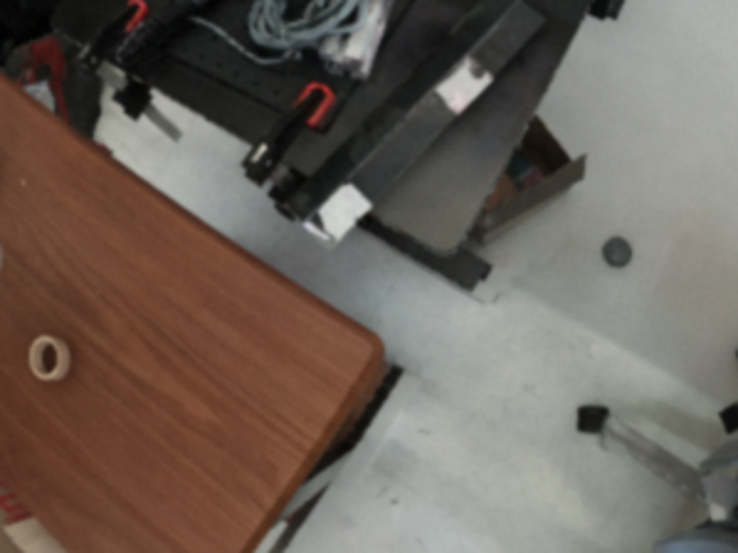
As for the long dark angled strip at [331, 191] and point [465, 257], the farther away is point [465, 257].
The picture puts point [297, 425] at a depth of 0.428 m.
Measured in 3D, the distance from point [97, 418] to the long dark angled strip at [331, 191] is 0.296 m.
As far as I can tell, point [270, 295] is 0.449 m from the camera.
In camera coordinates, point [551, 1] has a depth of 0.479 m.
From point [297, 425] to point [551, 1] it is 0.452 m.
